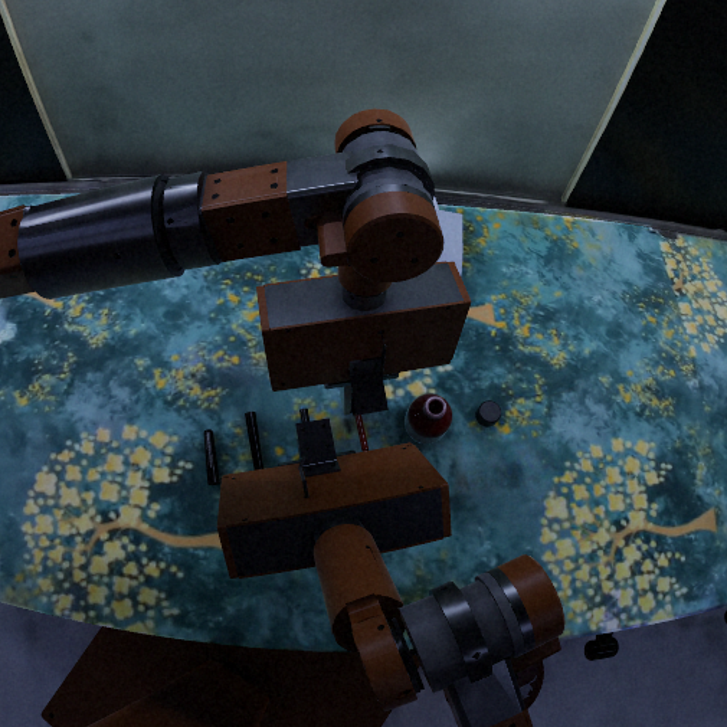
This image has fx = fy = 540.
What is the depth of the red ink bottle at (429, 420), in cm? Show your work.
Physical span ~ 4.5 cm
Endpoints: (411, 402), (443, 434)
Apparent span = sqrt((443 - 411)**2 + (434 - 402)**2) = 45 px
Depth = focal length * physical span / apparent span = 540 * 4.5 / 45 = 54.0 cm
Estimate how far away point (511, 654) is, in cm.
20.7
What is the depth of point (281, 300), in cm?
39.6
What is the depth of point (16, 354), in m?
0.556
